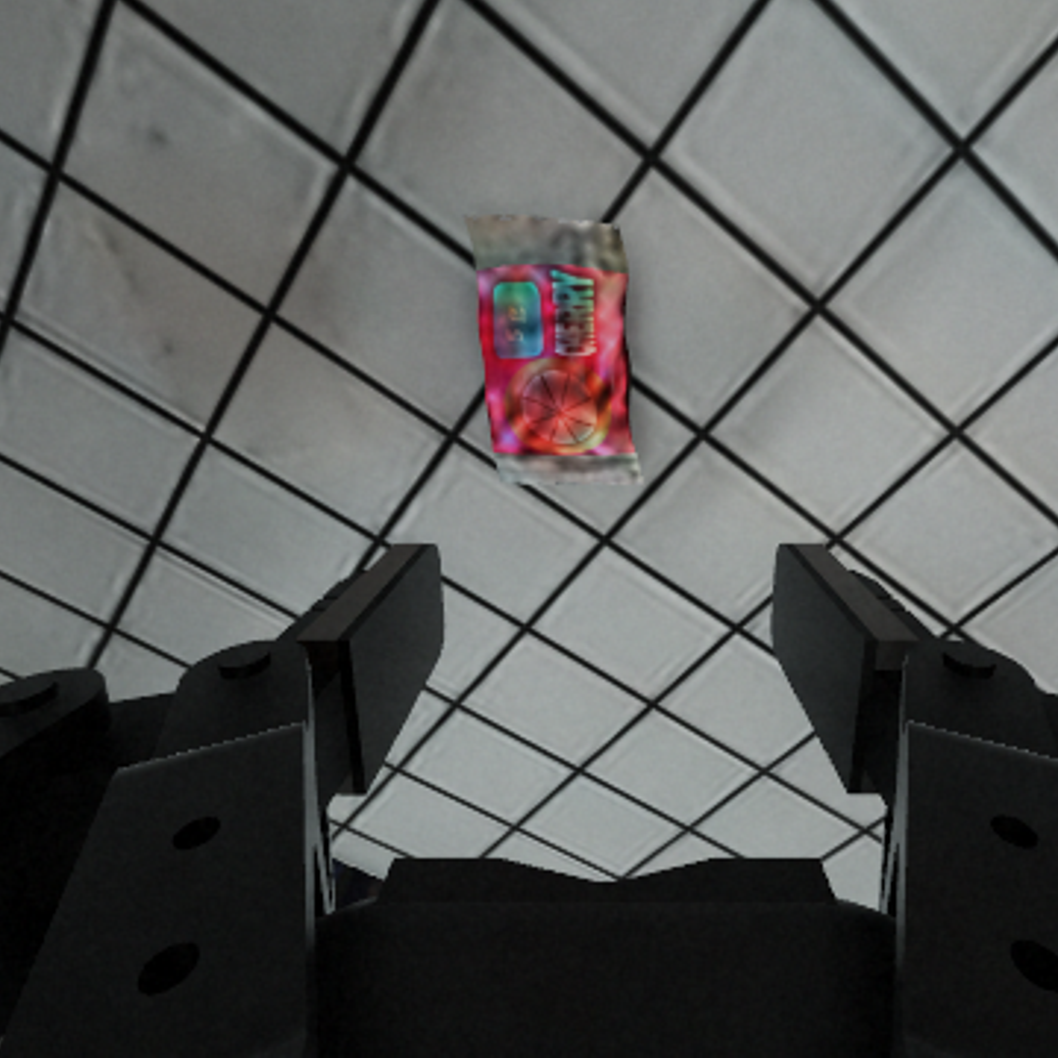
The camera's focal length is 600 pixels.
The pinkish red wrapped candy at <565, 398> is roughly 3.2 centimeters across.
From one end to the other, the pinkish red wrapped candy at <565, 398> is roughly 6.1 centimeters.
